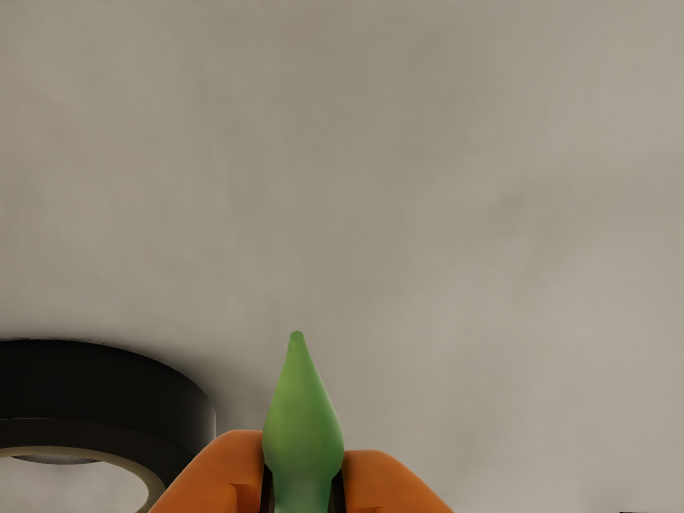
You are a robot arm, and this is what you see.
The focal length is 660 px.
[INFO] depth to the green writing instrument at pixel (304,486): 6 cm
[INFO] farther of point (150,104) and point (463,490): point (463,490)
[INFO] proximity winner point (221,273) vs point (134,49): point (134,49)
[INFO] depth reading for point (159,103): 9 cm
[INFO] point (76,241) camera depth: 10 cm
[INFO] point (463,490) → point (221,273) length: 12 cm
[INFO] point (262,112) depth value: 9 cm
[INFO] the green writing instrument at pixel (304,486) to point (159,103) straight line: 5 cm
